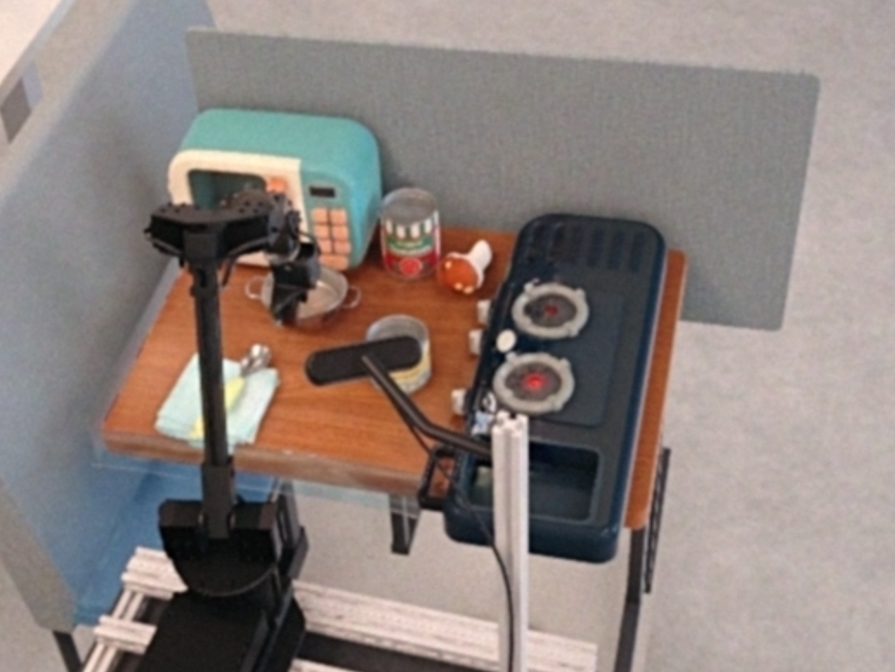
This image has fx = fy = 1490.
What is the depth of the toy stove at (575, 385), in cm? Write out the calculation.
Physical span: about 17.6 cm
Edge pixels: (475, 369), (643, 397)
Span in the image = sqrt((643 - 475)^2 + (397 - 369)^2) = 170 px
Distance = focal length * physical span / span in the image = 1490 * 17.6 / 170 = 154.3 cm
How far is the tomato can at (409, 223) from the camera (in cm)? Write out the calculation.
Physical span: about 10.5 cm
Edge pixels: (407, 189), (413, 279)
Span in the image = sqrt((413 - 407)^2 + (279 - 189)^2) = 90 px
Distance = focal length * physical span / span in the image = 1490 * 10.5 / 90 = 173.8 cm
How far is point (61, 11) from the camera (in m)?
2.233
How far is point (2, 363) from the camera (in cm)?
157.5
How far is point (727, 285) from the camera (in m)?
1.771
